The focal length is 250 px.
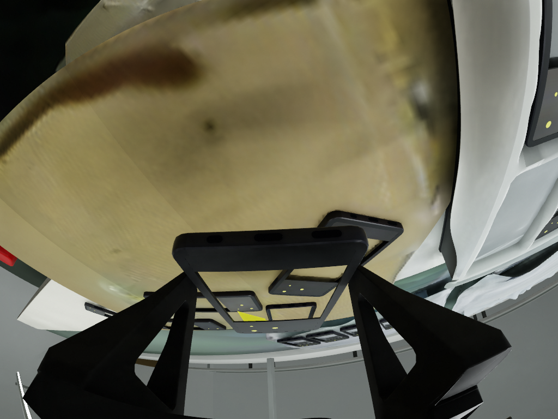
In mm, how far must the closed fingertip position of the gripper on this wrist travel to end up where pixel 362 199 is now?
92

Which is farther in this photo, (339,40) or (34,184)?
(34,184)

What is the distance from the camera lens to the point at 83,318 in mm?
570

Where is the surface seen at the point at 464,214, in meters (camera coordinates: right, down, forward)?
(0.119, 0.003, 0.132)

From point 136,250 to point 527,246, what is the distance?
1.376ft

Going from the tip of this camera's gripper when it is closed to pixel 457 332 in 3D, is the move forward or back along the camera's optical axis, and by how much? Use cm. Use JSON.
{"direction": "back", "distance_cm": 6.7}

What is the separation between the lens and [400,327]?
0.066 m

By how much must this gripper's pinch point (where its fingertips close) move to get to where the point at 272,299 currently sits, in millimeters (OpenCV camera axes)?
(-6, 92, 217)

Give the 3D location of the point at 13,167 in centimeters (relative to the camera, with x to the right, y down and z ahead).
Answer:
(-21.0, -3.3, 11.8)

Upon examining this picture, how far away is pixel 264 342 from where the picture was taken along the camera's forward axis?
86.1cm

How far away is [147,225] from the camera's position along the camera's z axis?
18.4 cm

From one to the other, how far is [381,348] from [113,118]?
0.554 feet

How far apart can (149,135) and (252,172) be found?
0.064 metres

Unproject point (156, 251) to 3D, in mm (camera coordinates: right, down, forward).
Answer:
(-115, 39, 216)

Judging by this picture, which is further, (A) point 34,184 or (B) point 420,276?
(B) point 420,276

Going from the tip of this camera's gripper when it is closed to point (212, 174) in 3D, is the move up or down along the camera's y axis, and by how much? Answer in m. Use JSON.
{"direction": "up", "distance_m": 0.053}

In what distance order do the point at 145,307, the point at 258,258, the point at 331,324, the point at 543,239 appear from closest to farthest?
the point at 145,307 → the point at 258,258 → the point at 543,239 → the point at 331,324

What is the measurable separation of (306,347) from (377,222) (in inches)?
32.18

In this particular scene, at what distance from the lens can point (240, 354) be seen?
1236 mm

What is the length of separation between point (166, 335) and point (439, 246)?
3.026ft

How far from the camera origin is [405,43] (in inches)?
3.38

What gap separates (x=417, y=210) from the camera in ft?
0.607

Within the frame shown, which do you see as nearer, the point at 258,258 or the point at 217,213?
the point at 258,258

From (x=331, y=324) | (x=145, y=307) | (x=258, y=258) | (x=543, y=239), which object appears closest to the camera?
(x=145, y=307)

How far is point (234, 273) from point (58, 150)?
199mm

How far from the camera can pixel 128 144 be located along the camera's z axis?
0.122 metres

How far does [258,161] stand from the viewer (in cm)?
14.0
